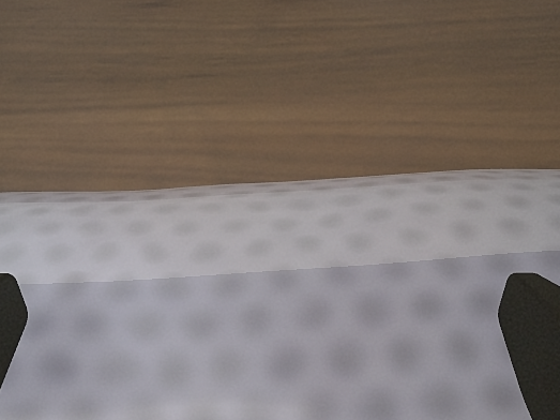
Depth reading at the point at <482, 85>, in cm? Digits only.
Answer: 26.1
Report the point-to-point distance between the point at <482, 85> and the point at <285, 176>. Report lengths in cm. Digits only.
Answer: 12.5
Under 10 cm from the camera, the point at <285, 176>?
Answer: No.
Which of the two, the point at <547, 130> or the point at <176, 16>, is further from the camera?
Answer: point at <176, 16>
